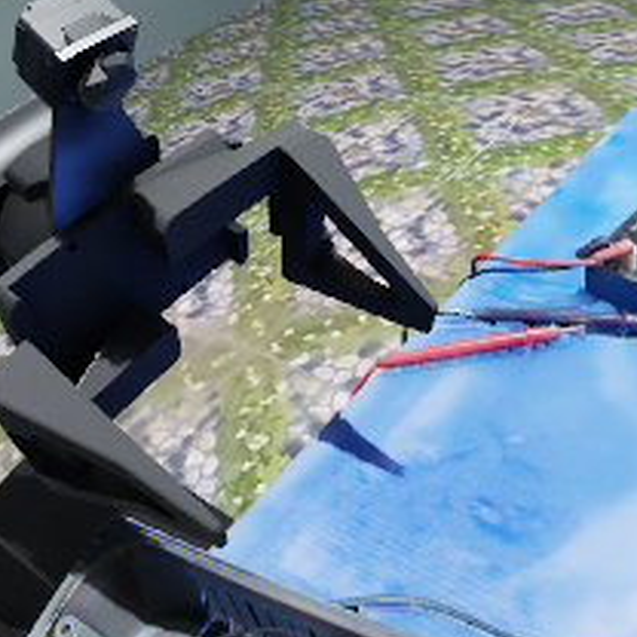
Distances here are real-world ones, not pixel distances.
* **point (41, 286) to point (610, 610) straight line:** 23.2 cm
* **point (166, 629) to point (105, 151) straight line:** 18.7 cm
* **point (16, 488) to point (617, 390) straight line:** 99.6 cm
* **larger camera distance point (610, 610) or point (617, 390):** point (617, 390)
